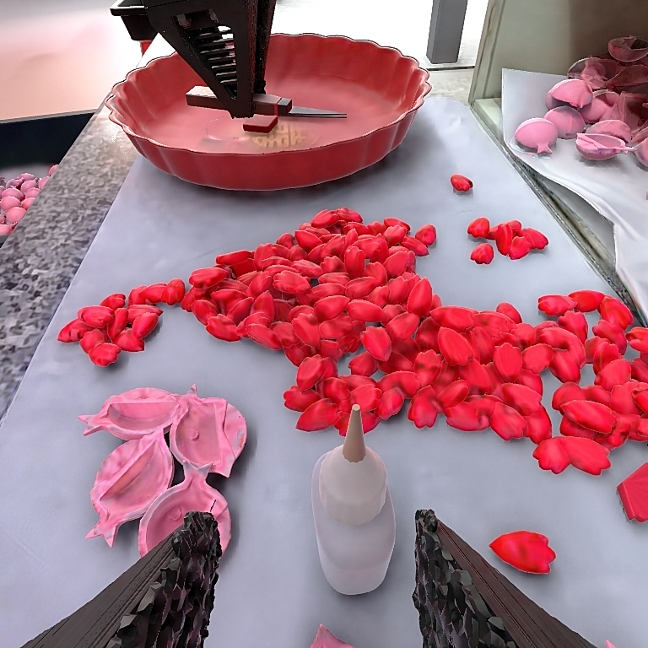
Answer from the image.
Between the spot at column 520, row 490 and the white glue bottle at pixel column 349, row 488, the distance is 4 in.
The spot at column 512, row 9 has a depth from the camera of 14 in.
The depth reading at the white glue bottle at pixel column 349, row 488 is 4 in.
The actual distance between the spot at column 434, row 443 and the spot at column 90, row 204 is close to 12 in.
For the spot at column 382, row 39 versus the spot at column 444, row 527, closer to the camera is the spot at column 444, row 527.
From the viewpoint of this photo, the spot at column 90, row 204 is 13 in away.
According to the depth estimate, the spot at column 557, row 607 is 6 in from the camera.
